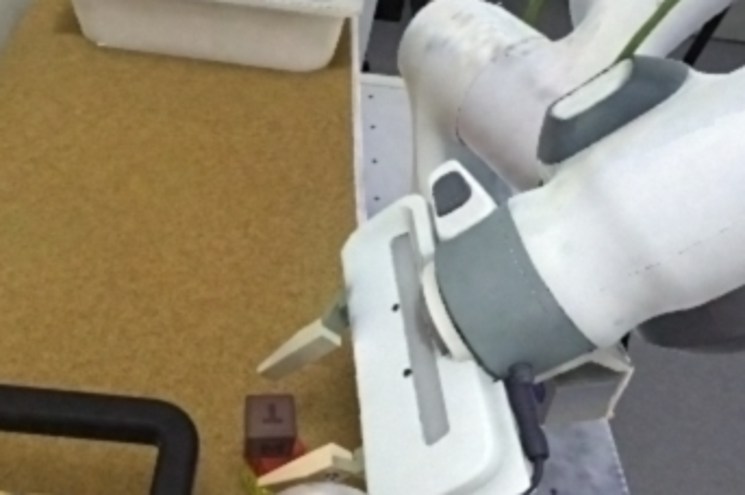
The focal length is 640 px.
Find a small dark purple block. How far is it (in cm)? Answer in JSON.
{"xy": [272, 422], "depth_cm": 42.5}
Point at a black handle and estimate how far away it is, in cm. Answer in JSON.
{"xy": [146, 415], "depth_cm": 36.0}
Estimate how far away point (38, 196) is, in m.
0.682
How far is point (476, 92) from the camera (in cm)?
53.9
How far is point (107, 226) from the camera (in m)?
0.664
